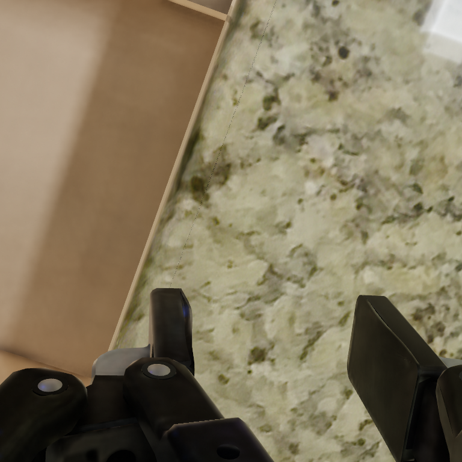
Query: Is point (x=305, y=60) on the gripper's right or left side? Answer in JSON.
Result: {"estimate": "right"}
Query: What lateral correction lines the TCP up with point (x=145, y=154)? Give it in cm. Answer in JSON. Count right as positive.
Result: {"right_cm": -2.4}
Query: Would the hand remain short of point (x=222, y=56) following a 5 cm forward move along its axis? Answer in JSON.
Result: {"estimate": true}
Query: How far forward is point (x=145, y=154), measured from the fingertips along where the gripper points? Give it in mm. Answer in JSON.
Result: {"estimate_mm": 250}
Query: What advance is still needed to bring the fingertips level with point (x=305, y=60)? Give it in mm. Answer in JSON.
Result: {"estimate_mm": 110}
